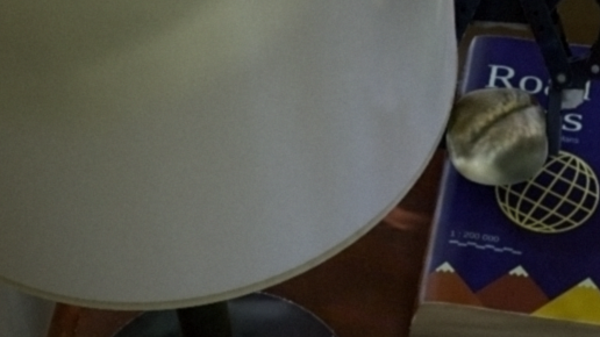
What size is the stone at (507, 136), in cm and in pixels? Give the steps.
True span ~ 5.3 cm
Endpoints: (446, 136), (546, 136)
Span in pixels = 546 - 446 = 100 px
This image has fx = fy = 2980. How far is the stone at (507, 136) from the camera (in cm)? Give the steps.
Depth = focal length * true span / span in pixels = 2980 * 5.3 / 100 = 157.9 cm
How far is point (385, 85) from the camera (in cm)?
124.1
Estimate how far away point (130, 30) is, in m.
1.137
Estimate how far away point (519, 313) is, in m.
1.567
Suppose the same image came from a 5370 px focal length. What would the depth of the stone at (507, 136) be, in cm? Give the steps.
Depth = focal length * true span / span in pixels = 5370 * 5.3 / 100 = 284.6 cm
